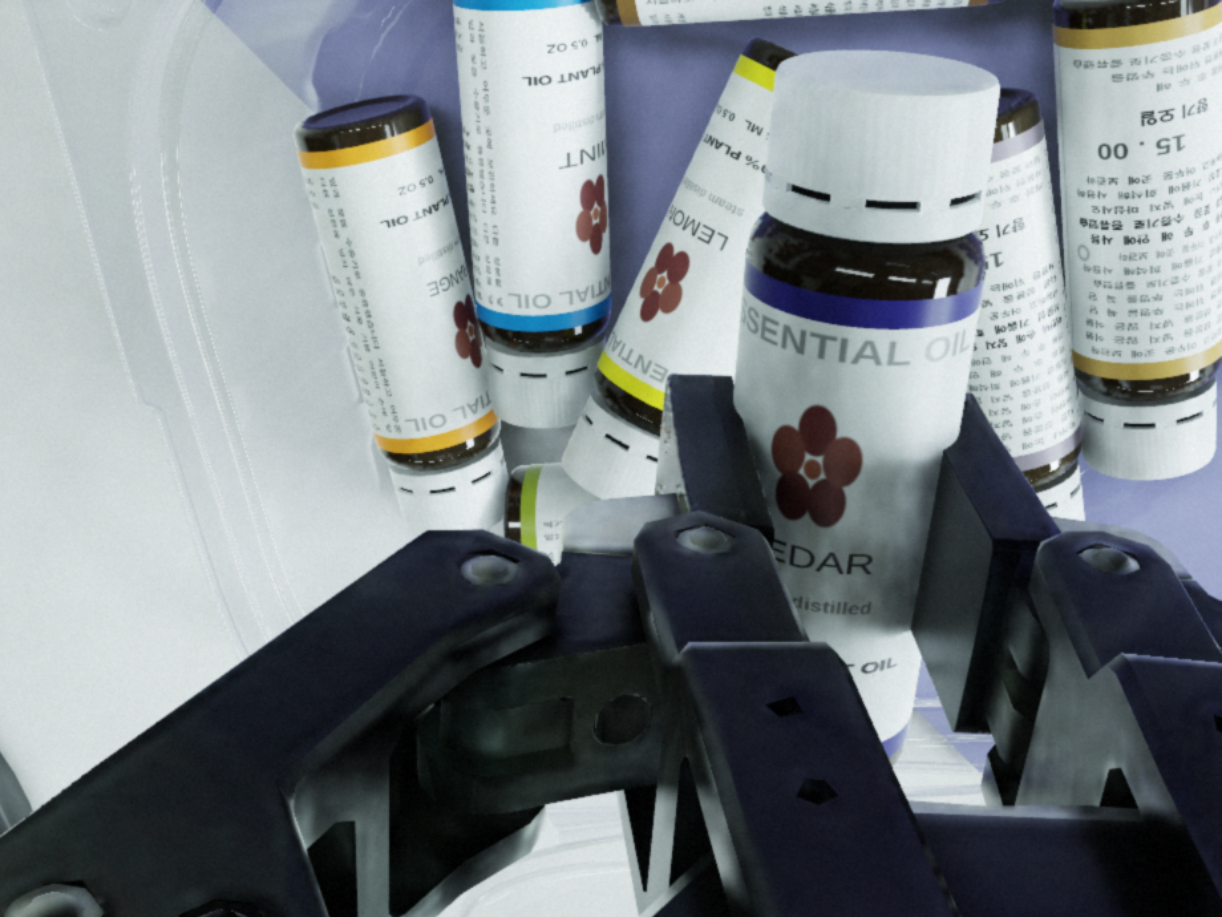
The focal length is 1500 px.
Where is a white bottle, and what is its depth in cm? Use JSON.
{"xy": [404, 241], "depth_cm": 25.4}
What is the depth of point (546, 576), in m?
0.121
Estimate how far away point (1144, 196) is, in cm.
22.7
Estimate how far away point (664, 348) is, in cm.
24.4
